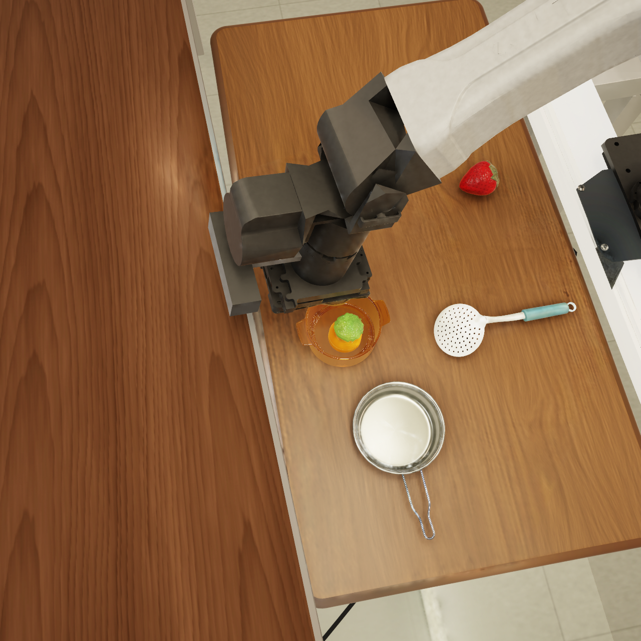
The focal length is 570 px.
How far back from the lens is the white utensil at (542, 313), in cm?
65.4
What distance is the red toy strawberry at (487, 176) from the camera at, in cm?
68.9
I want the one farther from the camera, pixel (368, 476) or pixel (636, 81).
pixel (636, 81)
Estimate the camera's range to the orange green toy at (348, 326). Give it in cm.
61.2
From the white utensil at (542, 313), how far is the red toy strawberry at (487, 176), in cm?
17.6
